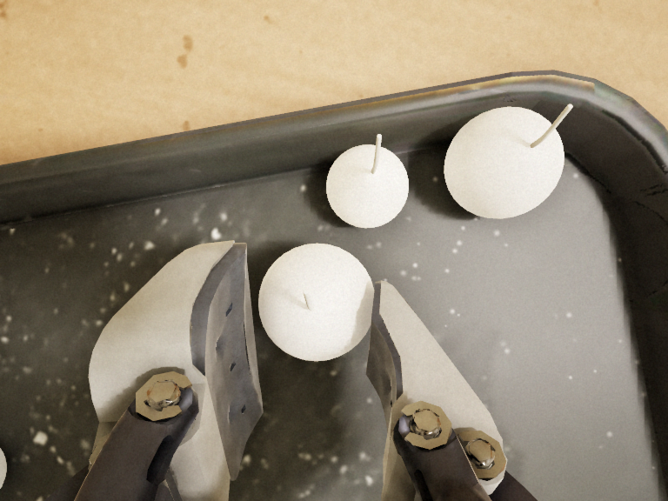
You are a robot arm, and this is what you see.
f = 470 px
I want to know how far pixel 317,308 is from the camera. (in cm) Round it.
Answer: 11 centimeters
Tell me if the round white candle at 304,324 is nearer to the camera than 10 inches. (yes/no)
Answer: yes
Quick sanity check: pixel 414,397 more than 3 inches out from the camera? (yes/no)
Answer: yes
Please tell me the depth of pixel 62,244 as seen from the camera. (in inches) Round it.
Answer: 6 inches
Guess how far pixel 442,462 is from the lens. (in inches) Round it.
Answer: 3 inches
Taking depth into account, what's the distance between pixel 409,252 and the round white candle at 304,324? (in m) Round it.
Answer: 0.06 meters
